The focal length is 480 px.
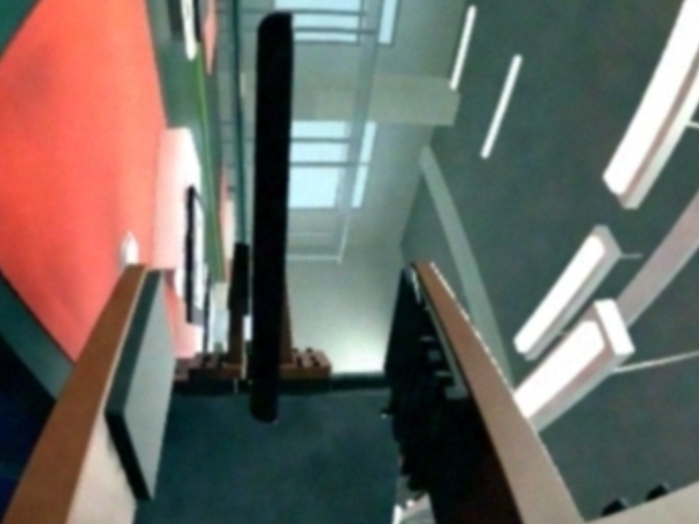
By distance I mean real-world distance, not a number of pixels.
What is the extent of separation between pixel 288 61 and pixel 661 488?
0.104 metres

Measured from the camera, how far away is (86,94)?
27.3 centimetres

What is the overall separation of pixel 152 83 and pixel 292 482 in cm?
44.3

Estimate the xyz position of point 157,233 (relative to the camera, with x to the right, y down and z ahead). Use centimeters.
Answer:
(-20.9, -3.1, 49.7)

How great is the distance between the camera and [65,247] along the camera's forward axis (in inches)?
9.78

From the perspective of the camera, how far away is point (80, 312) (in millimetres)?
271

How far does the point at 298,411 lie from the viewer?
0.226 metres

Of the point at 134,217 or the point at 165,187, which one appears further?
the point at 165,187

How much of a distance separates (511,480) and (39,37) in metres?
0.269

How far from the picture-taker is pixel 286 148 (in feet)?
0.351

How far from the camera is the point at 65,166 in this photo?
245mm

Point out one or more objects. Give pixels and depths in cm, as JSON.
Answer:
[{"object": "red mat", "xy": [80, 164], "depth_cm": 26.9}, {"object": "white box", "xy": [183, 166], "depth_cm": 51.8}]

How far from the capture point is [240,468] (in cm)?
22.2

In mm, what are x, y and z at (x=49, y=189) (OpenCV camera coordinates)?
(-161, -40, 223)

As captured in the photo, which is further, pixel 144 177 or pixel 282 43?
pixel 144 177

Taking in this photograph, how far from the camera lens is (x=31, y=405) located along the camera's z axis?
9.27 inches

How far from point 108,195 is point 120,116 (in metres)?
0.077

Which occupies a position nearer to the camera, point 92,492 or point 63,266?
point 92,492
